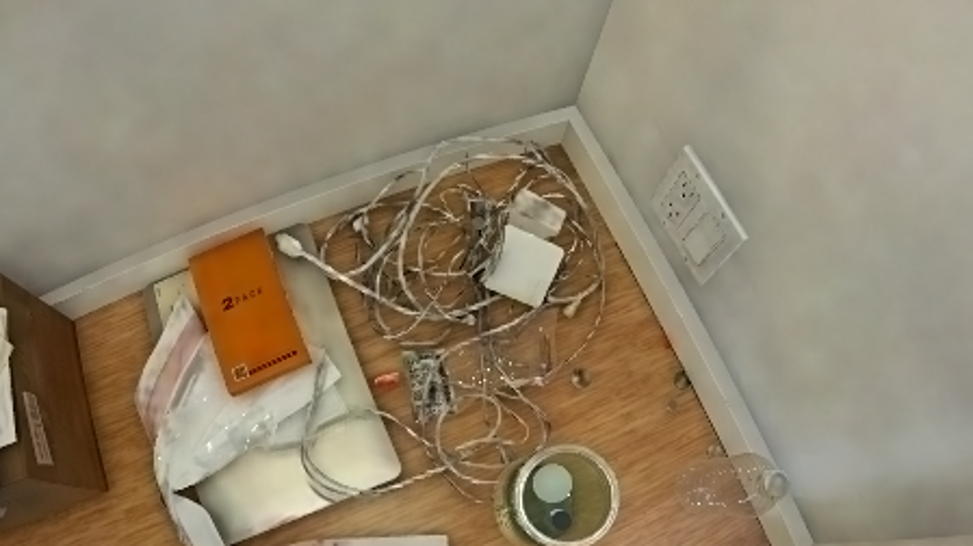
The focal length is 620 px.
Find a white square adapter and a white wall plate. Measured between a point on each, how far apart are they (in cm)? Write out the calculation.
White square adapter: pixel (510, 276), depth ≈ 66.5 cm
White wall plate: pixel (679, 211), depth ≈ 61.9 cm
Offset across the image ≈ 18.7 cm
Depth offset = 66.5 - 61.9 = 4.6 cm
Straight-line distance = √(offset across the image² + depth offset²) = √(18.7² + 4.6²) = 19.3 cm
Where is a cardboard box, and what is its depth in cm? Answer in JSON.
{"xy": [63, 423], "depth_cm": 48.6}
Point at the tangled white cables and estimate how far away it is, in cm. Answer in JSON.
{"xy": [282, 243], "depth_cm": 62.6}
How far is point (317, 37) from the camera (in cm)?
45.5
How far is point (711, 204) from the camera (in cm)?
56.5
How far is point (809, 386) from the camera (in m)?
0.54
